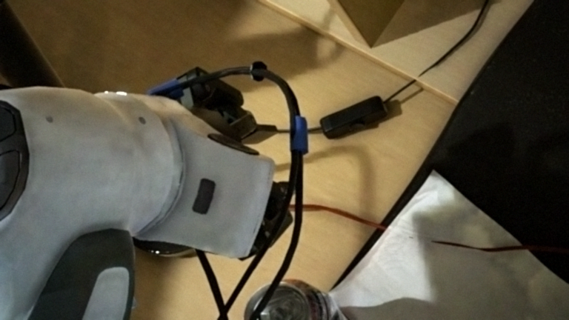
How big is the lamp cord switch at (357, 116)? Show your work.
Physical size ≈ 5.9 cm
Opposite edges: (322, 131), (385, 105)
Apparent size = √((385 - 322)² + (131 - 105)²) = 68 px
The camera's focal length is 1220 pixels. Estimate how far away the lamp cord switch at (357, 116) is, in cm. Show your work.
Depth = focal length · physical size / apparent size = 1220 · 5.9 / 68 = 105.9 cm
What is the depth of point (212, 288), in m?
0.771
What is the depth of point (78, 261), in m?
0.646
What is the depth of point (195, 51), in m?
1.168
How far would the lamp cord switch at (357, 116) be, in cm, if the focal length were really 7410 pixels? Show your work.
Depth = focal length · physical size / apparent size = 7410 · 5.9 / 68 = 642.9 cm
